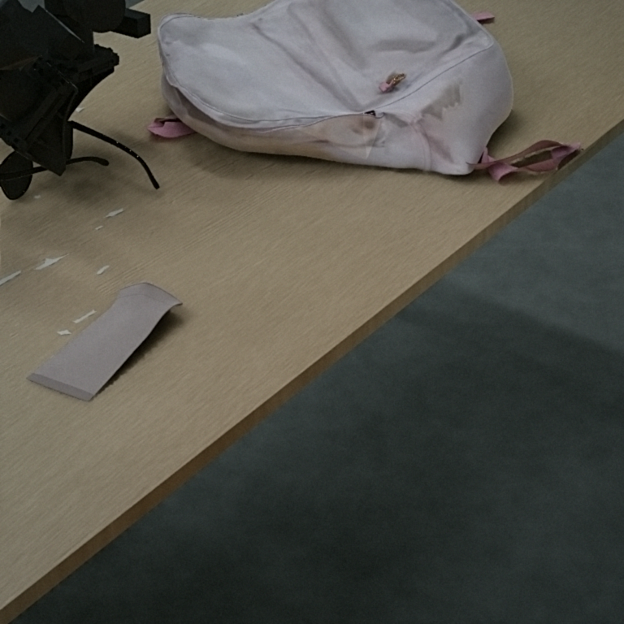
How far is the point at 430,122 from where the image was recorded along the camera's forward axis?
6.641 feet

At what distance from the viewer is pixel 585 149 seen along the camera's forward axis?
6.800 ft

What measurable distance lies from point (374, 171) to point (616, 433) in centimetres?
93.6

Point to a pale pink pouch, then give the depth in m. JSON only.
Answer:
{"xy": [137, 317], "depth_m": 1.759}

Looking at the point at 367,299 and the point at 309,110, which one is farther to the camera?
the point at 309,110

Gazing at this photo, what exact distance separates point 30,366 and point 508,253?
166.3cm

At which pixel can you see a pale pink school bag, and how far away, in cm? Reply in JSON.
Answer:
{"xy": [373, 58], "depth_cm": 213.2}

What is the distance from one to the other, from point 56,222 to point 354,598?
0.828 metres

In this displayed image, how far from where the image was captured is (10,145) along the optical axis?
1.899m

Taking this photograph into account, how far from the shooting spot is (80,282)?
1.847m

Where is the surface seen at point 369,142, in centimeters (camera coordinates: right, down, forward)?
(7.0, -20.8, 203.2)

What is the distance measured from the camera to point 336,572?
2.516 m

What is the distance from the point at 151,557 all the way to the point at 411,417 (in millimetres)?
535

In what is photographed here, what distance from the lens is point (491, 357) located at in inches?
116.34

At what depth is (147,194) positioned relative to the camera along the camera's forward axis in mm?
1999

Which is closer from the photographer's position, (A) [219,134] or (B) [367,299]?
(B) [367,299]

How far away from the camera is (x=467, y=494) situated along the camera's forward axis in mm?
2656

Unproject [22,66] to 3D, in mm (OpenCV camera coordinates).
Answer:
(-320, -271, 1829)

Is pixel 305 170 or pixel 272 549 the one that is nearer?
pixel 305 170
